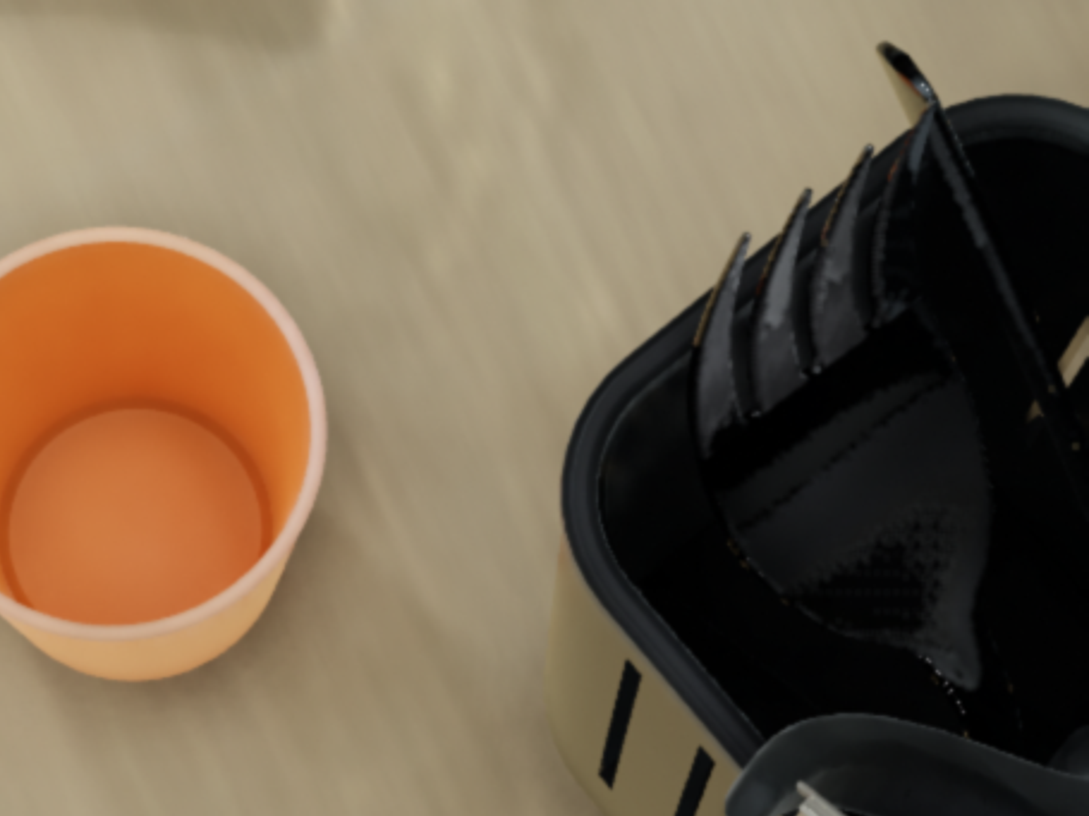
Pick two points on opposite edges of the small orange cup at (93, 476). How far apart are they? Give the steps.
Actual size ≈ 4.1 cm
Opposite edges: (18, 628), (208, 248)
Apparent size = √((208 − 18)² + (628 − 248)²) = 425 px
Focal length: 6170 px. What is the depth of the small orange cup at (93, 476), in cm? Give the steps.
Depth = focal length × actual size / apparent size = 6170 × 4.1 / 425 = 59.5 cm
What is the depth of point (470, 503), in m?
0.640
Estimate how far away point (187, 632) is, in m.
0.591
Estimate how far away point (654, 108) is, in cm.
64.9
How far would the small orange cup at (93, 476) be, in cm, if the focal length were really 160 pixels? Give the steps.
Depth = focal length × actual size / apparent size = 160 × 4.1 / 425 = 1.5 cm
